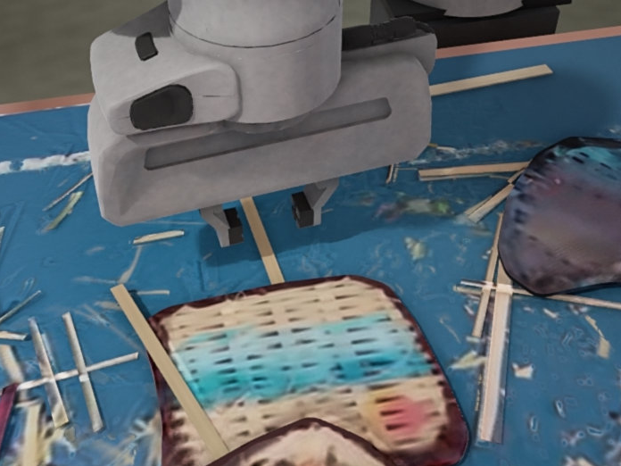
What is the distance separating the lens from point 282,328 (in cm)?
50.9

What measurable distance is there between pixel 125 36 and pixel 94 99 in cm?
4.3

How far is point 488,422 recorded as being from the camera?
467mm

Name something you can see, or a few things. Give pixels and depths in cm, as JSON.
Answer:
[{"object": "black rimmed woven panel", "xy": [558, 237], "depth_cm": 56.0}]

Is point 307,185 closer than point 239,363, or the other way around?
point 239,363

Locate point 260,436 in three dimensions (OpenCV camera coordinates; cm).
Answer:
(-2.7, 10.9, 45.1)

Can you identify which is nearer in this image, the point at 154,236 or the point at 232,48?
the point at 232,48

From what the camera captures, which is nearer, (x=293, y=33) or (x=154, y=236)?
(x=293, y=33)

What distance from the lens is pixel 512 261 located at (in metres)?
0.544

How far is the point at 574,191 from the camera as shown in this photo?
1.947ft

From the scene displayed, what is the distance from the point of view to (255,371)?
0.487m

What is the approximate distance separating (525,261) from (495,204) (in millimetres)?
61

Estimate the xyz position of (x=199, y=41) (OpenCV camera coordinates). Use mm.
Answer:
(-53, -91, 399)

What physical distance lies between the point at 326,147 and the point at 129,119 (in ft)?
0.405

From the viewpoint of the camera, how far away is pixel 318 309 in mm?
521

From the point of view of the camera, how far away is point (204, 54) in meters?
0.402

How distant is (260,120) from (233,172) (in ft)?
0.196

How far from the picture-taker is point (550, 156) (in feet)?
2.034
